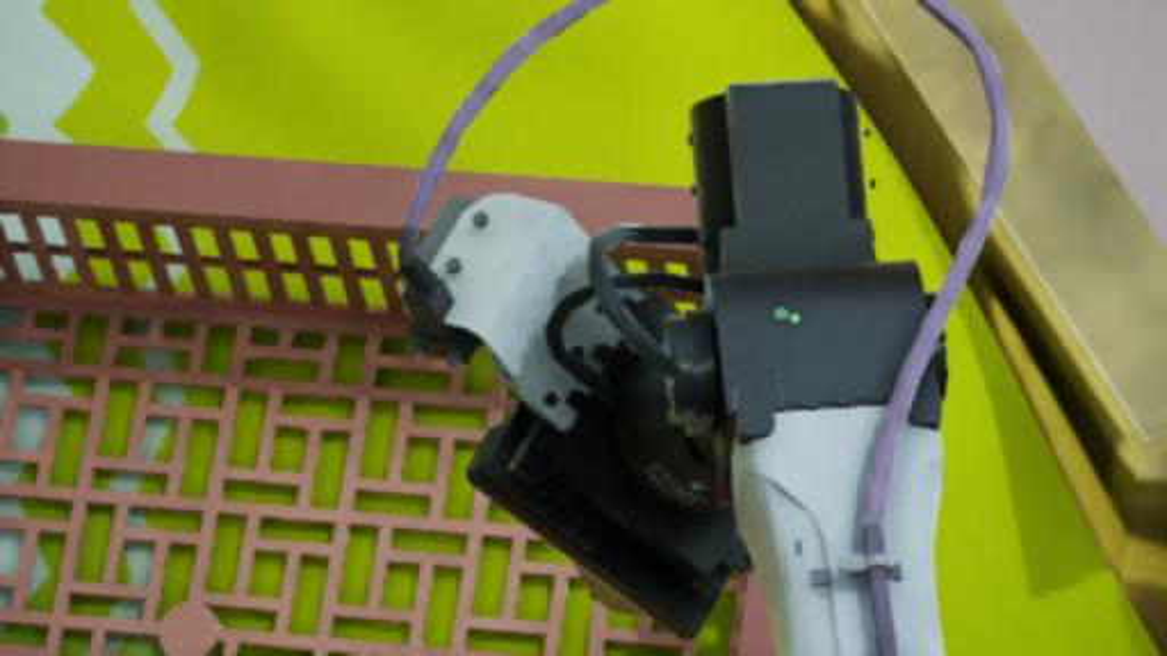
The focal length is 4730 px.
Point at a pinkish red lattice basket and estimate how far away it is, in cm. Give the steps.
Location: (222, 206)
Edges: (6, 397), (505, 397)
Size in the image = 505 - 6 = 499 px
True size: about 21.0 cm
Depth = focal length * true size / size in the image = 4730 * 21.0 / 499 = 199.1 cm
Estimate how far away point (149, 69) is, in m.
2.152
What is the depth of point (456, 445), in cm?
193.5
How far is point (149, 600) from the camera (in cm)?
192.1
